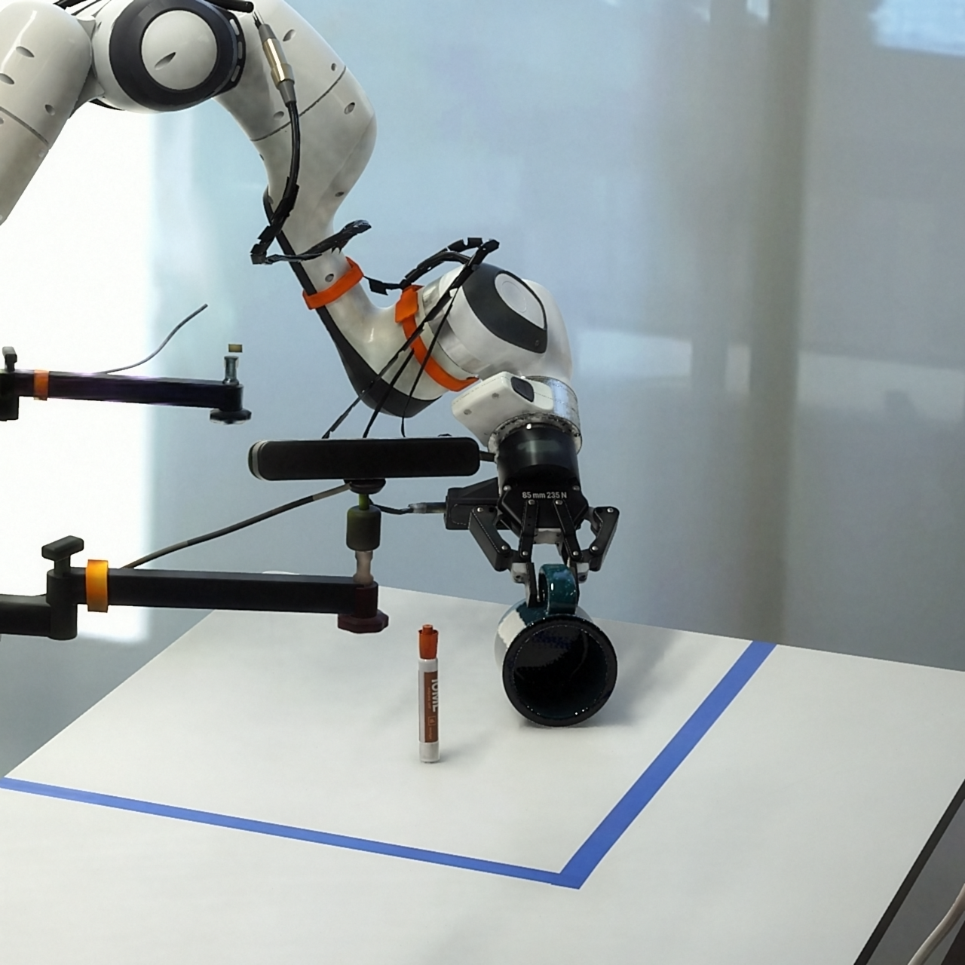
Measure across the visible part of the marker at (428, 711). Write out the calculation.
Actual span ~ 9.2 cm
Edges: (428, 659), (429, 762)
Span in the image = sqrt((429 - 428)**2 + (762 - 659)**2) = 103 px
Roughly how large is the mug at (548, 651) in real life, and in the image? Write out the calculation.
Actual span ~ 12.7 cm
Edges: (520, 600), (586, 719)
Span in the image = sqrt((586 - 520)**2 + (719 - 600)**2) = 136 px
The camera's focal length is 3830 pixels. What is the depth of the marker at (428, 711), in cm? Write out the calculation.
Distance from the camera = focal length * actual span / span in the image = 3830 * 9.2 / 103 = 342.1 cm
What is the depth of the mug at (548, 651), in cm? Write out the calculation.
Distance from the camera = focal length * actual span / span in the image = 3830 * 12.7 / 136 = 357.7 cm
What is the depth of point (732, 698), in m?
3.497
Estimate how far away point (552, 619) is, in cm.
338.1
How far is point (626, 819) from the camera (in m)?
3.211
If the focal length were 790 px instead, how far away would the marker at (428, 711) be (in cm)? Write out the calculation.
Distance from the camera = focal length * actual span / span in the image = 790 * 9.2 / 103 = 70.6 cm
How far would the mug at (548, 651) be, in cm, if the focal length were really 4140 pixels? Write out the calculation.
Distance from the camera = focal length * actual span / span in the image = 4140 * 12.7 / 136 = 386.6 cm
